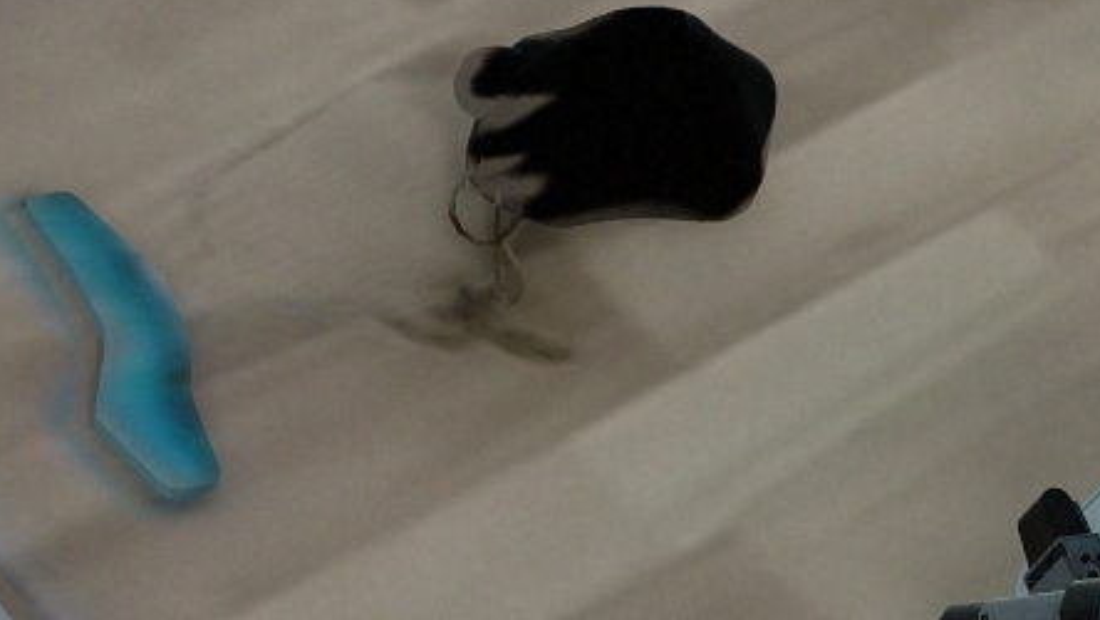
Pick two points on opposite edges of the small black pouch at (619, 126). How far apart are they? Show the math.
Real span: about 15.6 cm
Endpoints: (451, 194), (767, 67)
Span in the image = sqrt((767 - 451)^2 + (194 - 67)^2) = 341 px
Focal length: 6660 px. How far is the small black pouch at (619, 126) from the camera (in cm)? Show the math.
Depth = focal length * real span / span in the image = 6660 * 15.6 / 341 = 304.7 cm
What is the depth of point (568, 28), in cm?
300.6
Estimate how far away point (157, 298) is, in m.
2.949
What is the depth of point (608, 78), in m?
2.989
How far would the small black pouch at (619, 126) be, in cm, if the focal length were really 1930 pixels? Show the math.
Depth = focal length * real span / span in the image = 1930 * 15.6 / 341 = 88.3 cm
